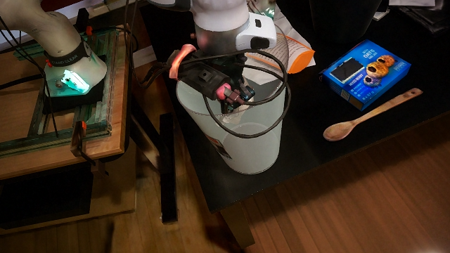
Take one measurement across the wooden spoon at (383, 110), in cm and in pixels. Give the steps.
Physical size: about 30.4 cm
Endpoints: (324, 137), (422, 93)
Apparent size = sqrt((422 - 324)^2 + (137 - 93)^2) = 107 px
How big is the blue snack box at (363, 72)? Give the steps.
Physical size: about 19.7 cm
Endpoints: (337, 94), (389, 52)
Apparent size = sqrt((389 - 337)^2 + (94 - 52)^2) = 67 px
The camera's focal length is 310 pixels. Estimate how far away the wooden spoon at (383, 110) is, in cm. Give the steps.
Depth = focal length * physical size / apparent size = 310 * 30.4 / 107 = 88.1 cm
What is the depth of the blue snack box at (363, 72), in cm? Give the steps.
Depth = focal length * physical size / apparent size = 310 * 19.7 / 67 = 91.1 cm
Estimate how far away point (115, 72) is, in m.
1.12
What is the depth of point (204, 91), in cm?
46.4
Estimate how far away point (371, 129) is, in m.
0.82
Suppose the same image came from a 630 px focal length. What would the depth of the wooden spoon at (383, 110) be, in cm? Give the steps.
Depth = focal length * physical size / apparent size = 630 * 30.4 / 107 = 179.0 cm
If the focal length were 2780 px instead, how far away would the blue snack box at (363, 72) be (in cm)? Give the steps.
Depth = focal length * physical size / apparent size = 2780 * 19.7 / 67 = 817.4 cm
